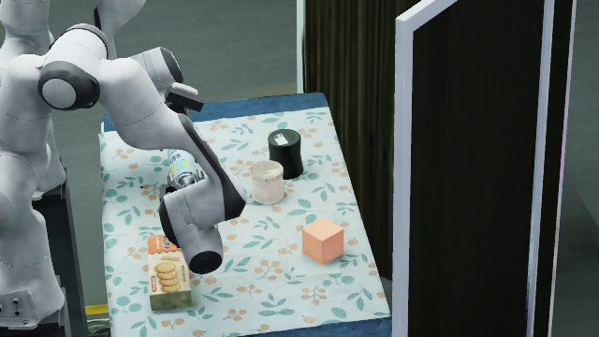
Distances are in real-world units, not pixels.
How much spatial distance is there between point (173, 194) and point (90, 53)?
0.360 metres

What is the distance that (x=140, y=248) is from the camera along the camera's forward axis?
3.651 m

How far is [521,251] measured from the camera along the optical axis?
314.9cm

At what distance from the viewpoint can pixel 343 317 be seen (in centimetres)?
341.4

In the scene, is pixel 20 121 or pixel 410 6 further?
pixel 410 6

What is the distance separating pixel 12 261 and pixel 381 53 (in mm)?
1367

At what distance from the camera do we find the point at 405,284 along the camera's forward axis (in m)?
2.769

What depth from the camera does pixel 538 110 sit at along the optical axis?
9.836 ft

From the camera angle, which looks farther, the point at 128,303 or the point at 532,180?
the point at 128,303

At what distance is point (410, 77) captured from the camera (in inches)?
100.15

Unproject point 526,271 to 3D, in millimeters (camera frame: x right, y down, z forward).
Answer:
(464, 211, 3204)

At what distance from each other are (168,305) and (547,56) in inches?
41.16

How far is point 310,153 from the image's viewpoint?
3973 millimetres

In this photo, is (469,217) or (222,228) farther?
(222,228)

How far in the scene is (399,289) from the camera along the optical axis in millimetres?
2763

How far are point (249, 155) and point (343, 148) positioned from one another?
64.1cm

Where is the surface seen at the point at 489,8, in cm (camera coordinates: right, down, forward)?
(32.7, -27.5, 270.1)
